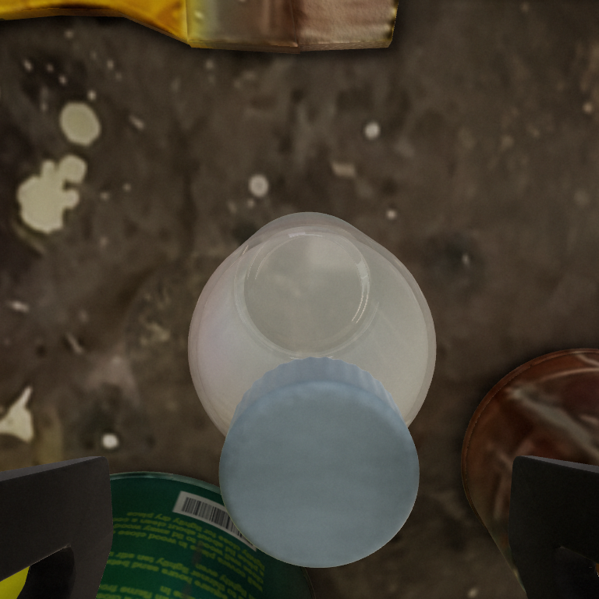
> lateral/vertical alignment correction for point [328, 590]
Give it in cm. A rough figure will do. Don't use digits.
One centimetre right and fifteen centimetres down.
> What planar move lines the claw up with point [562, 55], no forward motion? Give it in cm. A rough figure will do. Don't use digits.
Eleven centimetres right and ten centimetres up.
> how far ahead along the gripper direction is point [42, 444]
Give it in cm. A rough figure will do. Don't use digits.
Eighteen centimetres.
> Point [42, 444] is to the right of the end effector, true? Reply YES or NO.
NO.
